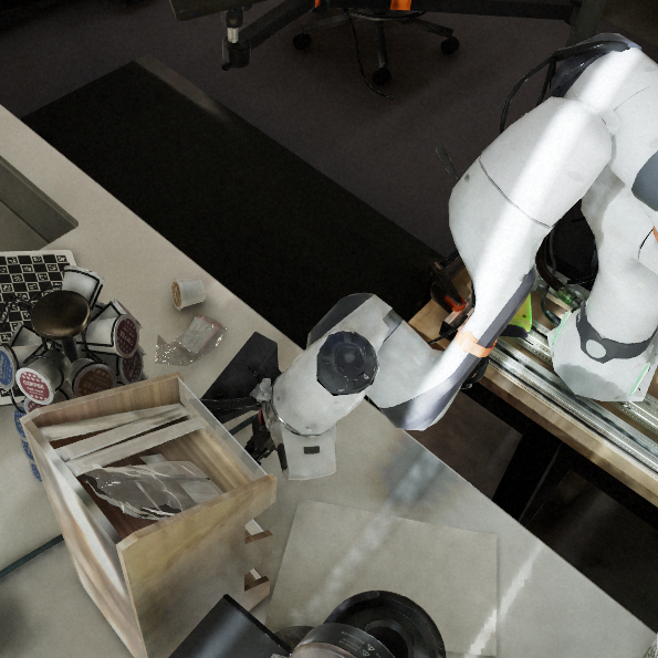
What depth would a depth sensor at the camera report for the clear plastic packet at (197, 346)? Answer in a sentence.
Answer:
The depth is 4.5ft.
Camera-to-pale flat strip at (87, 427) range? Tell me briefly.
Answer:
Around 2.8ft.
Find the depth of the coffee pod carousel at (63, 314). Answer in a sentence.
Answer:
It's roughly 3.2ft from the lens.
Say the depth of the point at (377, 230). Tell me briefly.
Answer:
Looks like 9.0ft.
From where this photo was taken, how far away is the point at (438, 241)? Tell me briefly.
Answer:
Depth: 9.0ft.
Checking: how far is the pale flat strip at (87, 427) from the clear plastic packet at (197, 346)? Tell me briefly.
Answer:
~1.6ft
